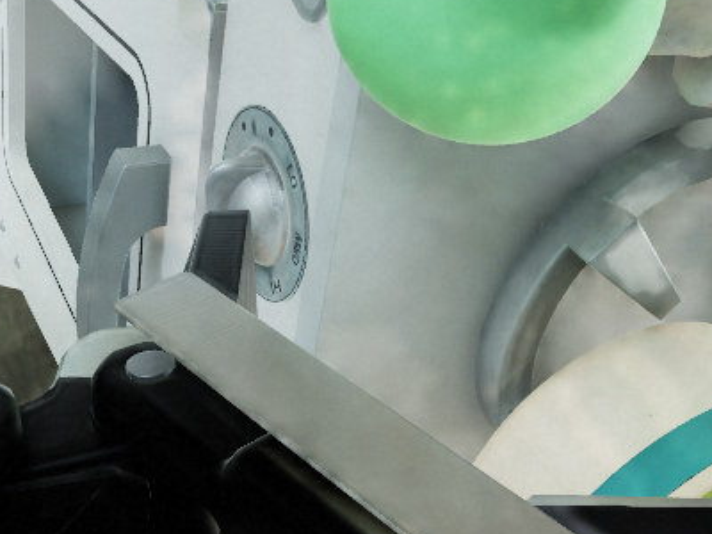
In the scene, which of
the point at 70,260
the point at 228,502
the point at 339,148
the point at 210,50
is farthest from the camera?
the point at 70,260

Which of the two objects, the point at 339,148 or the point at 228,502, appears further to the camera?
the point at 339,148

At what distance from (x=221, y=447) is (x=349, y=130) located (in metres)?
0.20

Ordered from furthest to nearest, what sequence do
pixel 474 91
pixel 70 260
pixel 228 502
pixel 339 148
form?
1. pixel 70 260
2. pixel 339 148
3. pixel 474 91
4. pixel 228 502

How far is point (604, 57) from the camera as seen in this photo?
0.747 ft

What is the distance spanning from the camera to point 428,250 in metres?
0.33

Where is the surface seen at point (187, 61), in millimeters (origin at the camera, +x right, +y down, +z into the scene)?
(-55, -67, 385)

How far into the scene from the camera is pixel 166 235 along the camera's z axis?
42.8 centimetres

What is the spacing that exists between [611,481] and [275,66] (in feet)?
0.48

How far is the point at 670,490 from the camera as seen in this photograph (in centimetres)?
29.9

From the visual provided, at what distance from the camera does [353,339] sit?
335 millimetres

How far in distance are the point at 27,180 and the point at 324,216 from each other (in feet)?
1.13

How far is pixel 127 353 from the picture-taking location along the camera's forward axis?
11.8 cm

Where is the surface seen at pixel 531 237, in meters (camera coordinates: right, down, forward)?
(0.051, -0.008, 0.347)

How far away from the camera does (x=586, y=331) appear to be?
38.6 centimetres

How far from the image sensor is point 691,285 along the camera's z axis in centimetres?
40.0

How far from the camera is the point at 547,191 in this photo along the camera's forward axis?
1.115ft

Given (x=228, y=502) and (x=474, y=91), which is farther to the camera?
(x=474, y=91)

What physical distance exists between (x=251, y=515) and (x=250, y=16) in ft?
0.88

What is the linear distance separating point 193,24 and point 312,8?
0.08 metres

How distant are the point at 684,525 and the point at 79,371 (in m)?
0.06

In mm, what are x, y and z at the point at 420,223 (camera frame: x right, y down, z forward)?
(17, -12, 323)
